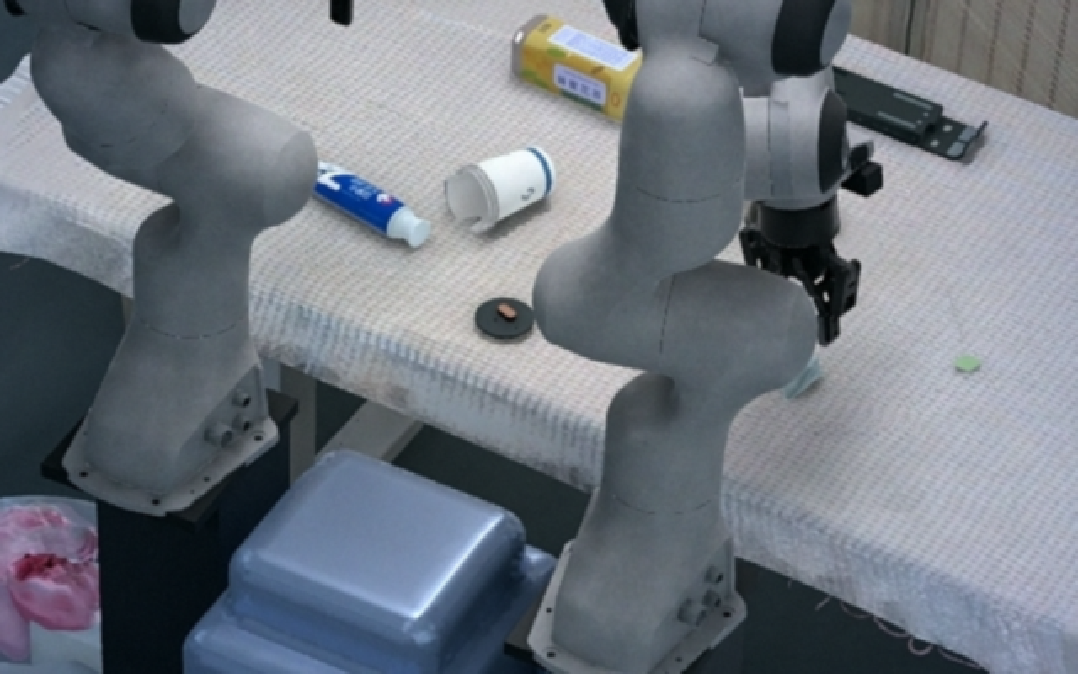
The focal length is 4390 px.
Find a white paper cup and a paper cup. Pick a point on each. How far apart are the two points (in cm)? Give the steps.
White paper cup: pixel (517, 172), depth ≈ 451.7 cm
Paper cup: pixel (467, 196), depth ≈ 455.6 cm
Gap across the image ≈ 5.7 cm
Depth gap = 455.6 − 451.7 = 3.9 cm
Straight-line distance = √(gap across the image² + depth gap²) = √(5.7² + 3.9²) = 6.9 cm
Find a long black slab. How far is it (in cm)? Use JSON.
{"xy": [917, 113], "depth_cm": 468.4}
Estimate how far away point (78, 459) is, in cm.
421.6
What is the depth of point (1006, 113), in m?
4.714
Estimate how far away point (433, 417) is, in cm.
440.5
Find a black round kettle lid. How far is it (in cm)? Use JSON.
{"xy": [499, 326], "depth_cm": 439.6}
